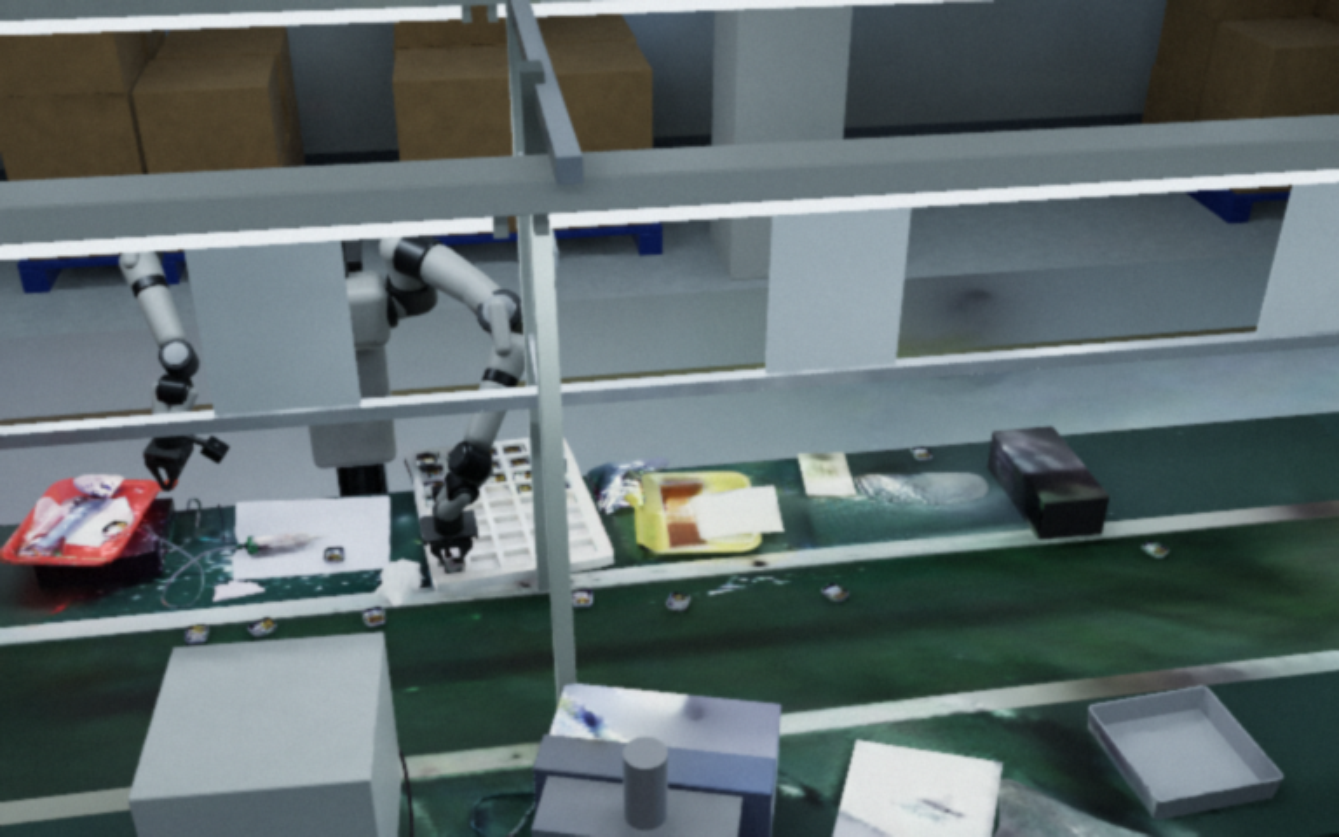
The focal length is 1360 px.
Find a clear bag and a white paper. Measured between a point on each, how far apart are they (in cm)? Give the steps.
Clear bag: pixel (905, 489), depth: about 285.6 cm
White paper: pixel (734, 510), depth: about 277.5 cm
Gap in the image plane: about 36.5 cm
Depth gap = 285.6 - 277.5 = 8.1 cm
Total distance = sqrt(gap in the image plane^2 + depth gap^2) = sqrt(36.5^2 + 8.1^2) = 37.4 cm
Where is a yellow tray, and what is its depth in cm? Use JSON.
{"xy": [733, 480], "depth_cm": 288.7}
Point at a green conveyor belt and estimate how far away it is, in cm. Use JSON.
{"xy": [1083, 611], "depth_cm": 253.1}
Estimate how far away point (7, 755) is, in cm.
219.1
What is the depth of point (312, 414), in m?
2.061
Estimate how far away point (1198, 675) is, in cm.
236.8
